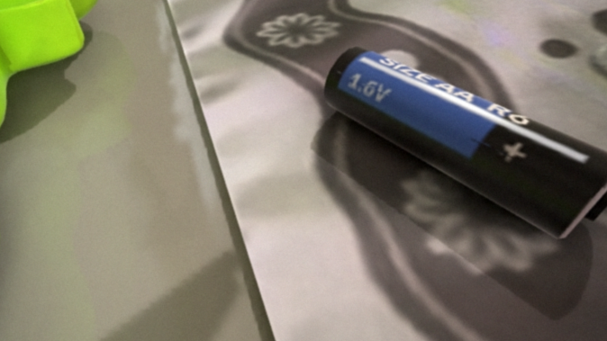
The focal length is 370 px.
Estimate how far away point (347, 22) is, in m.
0.115
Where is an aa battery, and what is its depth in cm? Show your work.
Location: (421, 106)
Edges: (453, 178), (487, 99)
Apparent size = √((487 - 453)² + (178 - 99)²) = 86 px
True size ≈ 1.4 cm
Depth = focal length · true size / apparent size = 370 · 1.4 / 86 = 6.0 cm
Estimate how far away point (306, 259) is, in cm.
6.3
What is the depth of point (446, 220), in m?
0.065
